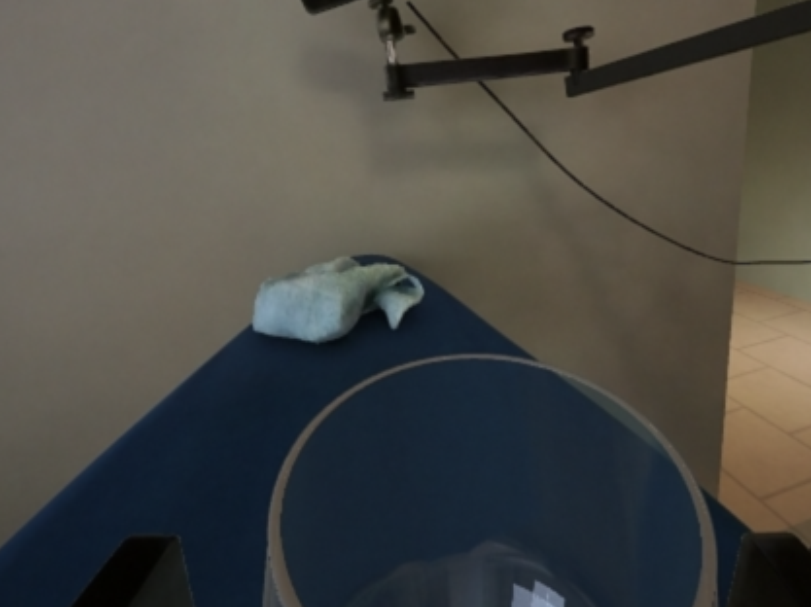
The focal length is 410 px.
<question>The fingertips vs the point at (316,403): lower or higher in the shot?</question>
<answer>lower</answer>
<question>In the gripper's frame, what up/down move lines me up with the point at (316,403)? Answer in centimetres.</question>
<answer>down: 10.2 centimetres</answer>
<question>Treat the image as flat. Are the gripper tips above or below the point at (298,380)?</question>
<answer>below</answer>
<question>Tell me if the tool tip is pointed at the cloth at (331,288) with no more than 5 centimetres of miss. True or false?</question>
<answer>false</answer>
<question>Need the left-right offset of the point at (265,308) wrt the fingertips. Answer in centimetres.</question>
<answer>left: 15.7 centimetres</answer>
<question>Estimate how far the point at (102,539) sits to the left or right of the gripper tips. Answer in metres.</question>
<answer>left: 0.155 metres</answer>
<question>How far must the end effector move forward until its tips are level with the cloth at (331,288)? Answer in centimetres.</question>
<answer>25.2 centimetres</answer>
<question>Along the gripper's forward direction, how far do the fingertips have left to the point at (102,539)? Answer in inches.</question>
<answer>3.1 inches</answer>
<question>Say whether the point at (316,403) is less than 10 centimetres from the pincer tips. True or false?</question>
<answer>false</answer>
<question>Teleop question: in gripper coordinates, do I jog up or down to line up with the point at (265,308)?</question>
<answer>down</answer>
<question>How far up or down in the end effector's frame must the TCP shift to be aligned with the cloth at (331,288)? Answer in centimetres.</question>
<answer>down: 5.4 centimetres</answer>
